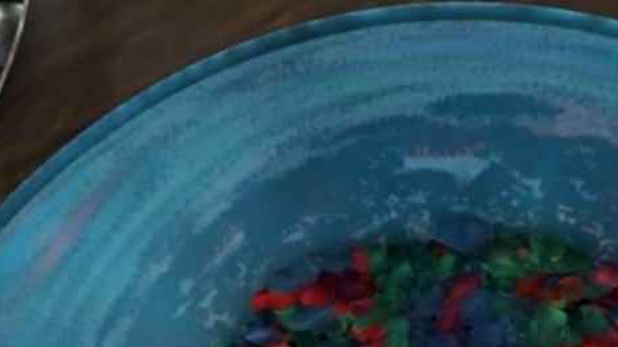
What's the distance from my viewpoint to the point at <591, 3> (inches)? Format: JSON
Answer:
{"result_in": 9.9}
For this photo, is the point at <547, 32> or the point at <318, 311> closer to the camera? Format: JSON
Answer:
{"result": "point at <547, 32>"}
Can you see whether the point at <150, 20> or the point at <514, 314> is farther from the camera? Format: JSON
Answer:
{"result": "point at <150, 20>"}
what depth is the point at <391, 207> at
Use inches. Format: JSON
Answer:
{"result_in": 7.7}
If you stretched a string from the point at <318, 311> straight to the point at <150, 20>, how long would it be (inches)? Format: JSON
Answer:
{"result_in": 3.5}
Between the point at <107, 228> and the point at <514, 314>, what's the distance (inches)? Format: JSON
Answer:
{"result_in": 2.9}
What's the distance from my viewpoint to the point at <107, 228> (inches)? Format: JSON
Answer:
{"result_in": 6.8}
